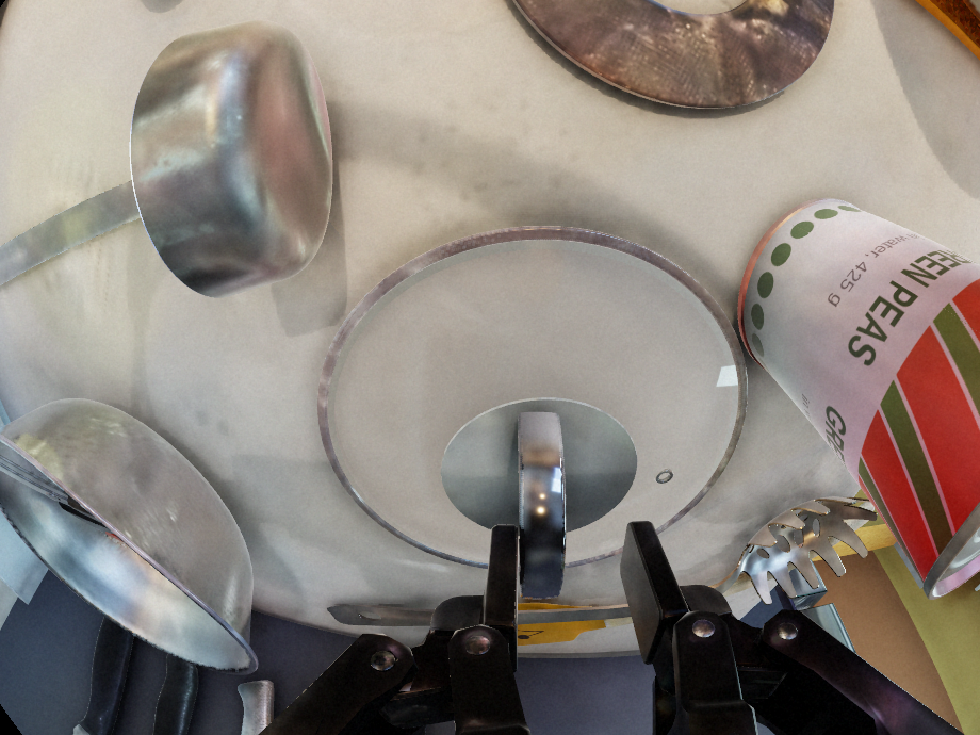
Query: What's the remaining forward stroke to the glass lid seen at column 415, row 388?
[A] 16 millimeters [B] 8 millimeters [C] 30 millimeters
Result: [C] 30 millimeters
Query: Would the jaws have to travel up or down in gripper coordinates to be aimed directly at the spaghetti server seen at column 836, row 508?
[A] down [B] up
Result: [A] down
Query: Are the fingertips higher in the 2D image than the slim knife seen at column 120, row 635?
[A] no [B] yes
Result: [B] yes
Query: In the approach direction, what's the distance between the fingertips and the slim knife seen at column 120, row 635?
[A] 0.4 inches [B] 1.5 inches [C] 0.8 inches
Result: [A] 0.4 inches
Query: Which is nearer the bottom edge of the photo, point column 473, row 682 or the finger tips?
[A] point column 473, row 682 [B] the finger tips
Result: [A] point column 473, row 682
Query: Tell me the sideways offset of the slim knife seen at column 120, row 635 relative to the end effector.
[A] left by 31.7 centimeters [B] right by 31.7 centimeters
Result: [A] left by 31.7 centimeters
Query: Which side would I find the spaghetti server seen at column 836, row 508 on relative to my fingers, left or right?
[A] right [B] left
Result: [A] right
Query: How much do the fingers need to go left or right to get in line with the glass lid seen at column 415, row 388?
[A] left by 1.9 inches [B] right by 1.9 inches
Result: [A] left by 1.9 inches
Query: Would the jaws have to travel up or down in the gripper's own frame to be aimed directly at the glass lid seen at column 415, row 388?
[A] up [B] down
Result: [A] up
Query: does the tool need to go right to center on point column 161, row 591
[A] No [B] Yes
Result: [A] No
